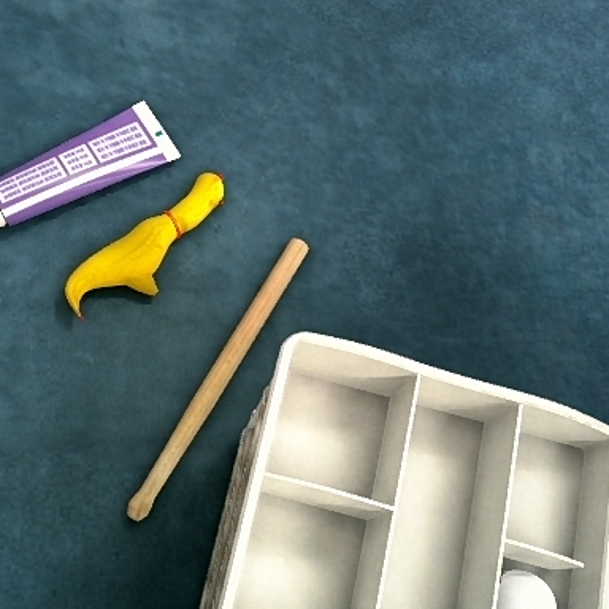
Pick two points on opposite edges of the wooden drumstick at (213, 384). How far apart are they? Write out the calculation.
Physical span ≈ 23.1 cm
Edge pixels: (132, 518), (301, 241)
Span in pixels = sqrt((301 - 132)^2 + (518 - 241)^2) = 324 px
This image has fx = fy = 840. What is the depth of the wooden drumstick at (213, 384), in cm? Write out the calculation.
Depth = focal length * physical span / span in pixels = 840 * 23.1 / 324 = 59.9 cm
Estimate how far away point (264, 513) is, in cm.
38.1
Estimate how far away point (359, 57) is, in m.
0.693
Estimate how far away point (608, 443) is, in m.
0.378
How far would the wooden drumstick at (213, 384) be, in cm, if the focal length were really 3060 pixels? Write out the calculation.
Depth = focal length * physical span / span in pixels = 3060 * 23.1 / 324 = 218.2 cm
